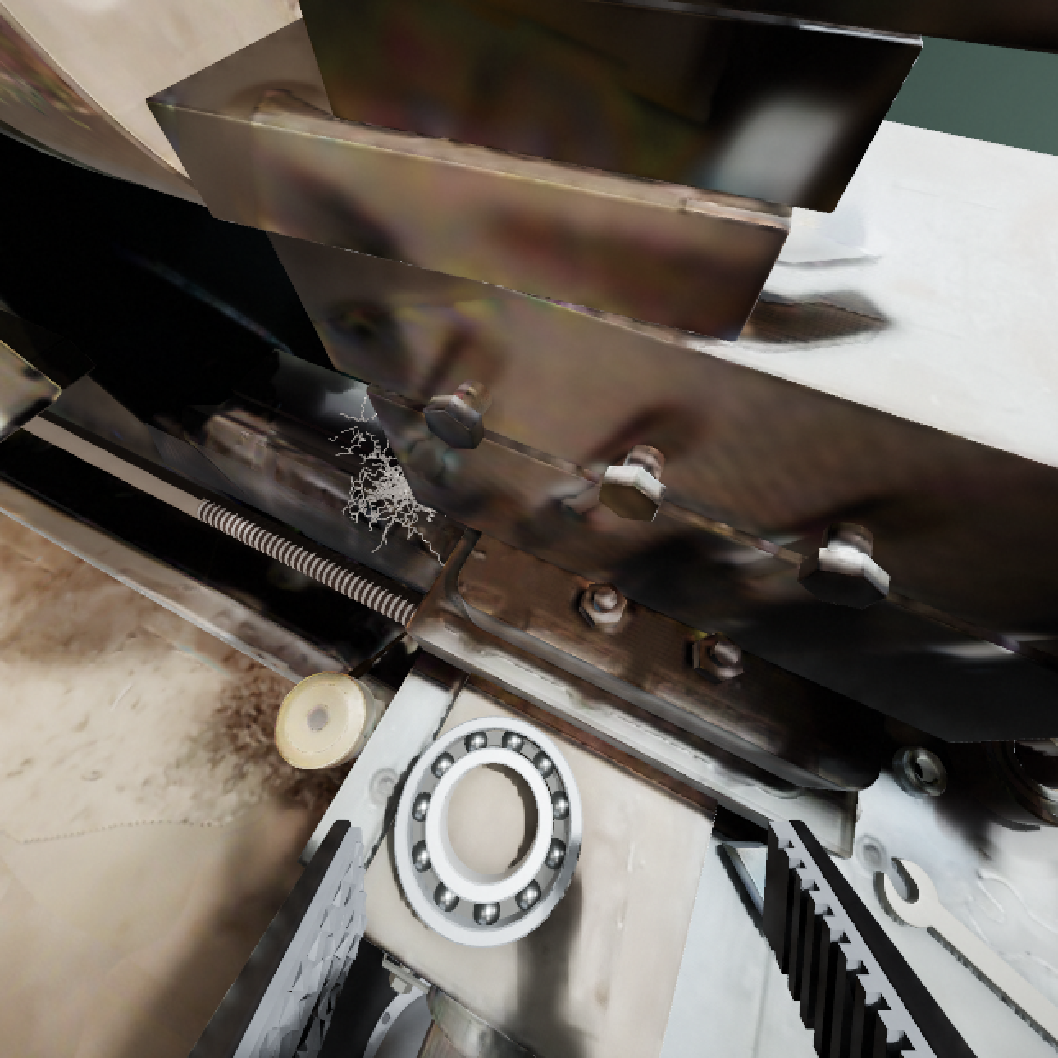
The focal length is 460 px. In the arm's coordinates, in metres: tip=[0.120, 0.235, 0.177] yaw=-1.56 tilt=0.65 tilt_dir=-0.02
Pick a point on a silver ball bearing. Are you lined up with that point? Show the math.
Silver ball bearing: pixel (458, 911)
Going straight down, the gripper lands at: (551, 818)
Gap right in the picture ≈ -0.034 m
Gap up in the picture ≈ -0.027 m
Picture right, in the arm's axes = (cos(yaw), sin(yaw)) = (cos(-1.56), sin(-1.56)) = (0.011, -1.000)
Picture up, in the arm's axes = (-sin(yaw), cos(yaw)) = (1.000, 0.011)
Move = gap right · picture right + gap up · picture up = -0.034 · (0.011, -1.000) + (-0.027) · (1.000, 0.011) = (-0.027, 0.034) m
Goal = tip + move = (0.120, 0.235) + (-0.027, 0.034) = (0.093, 0.269) m
Length of the move = √((-0.027)² + 0.034²) = 0.043 m
Lined up (within 0.02 m)? 0.043 ≥ 0.02, so no
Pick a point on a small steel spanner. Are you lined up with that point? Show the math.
Small steel spanner: pixel (940, 922)
Going straight down, the gripper lands at: (551, 818)
Gap right in the picture ≈ 0.156 m
Gap up in the picture ≈ -0.036 m
Picture right, in the arm's axes = (cos(yaw), sin(yaw)) = (cos(-1.56), sin(-1.56)) = (0.011, -1.000)
Picture up, in the arm's axes = (-sin(yaw), cos(yaw)) = (1.000, 0.011)
Move = gap right · picture right + gap up · picture up = 0.156 · (0.011, -1.000) + (-0.036) · (1.000, 0.011) = (-0.034, -0.156) m
Goal = tip + move = (0.120, 0.235) + (-0.034, -0.156) = (0.086, 0.079) m
Length of the move = √((-0.034)² + (-0.156)²) = 0.160 m
Lined up (within 0.02 m)? 0.160 ≥ 0.02, so no
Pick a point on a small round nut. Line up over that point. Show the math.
Small round nut: pixel (939, 779)
Going straight down, the gripper lands at: (551, 818)
Gap right in the picture ≈ 0.174 m
Gap up in the picture ≈ 0.012 m
Picture right, in the arm's axes = (cos(yaw), sin(yaw)) = (cos(-1.56), sin(-1.56)) = (0.011, -1.000)
Picture up, in the arm's axes = (-sin(yaw), cos(yaw)) = (1.000, 0.011)
Move = gap right · picture right + gap up · picture up = 0.174 · (0.011, -1.000) + 0.012 · (1.000, 0.011) = (0.014, -0.174) m
Goal = tip + move = (0.120, 0.235) + (0.014, -0.174) = (0.134, 0.061) m
Length of the move = √(0.014² + (-0.174)²) = 0.175 m
Lined up already (within 0.02 m)? 0.175 ≥ 0.02, so no
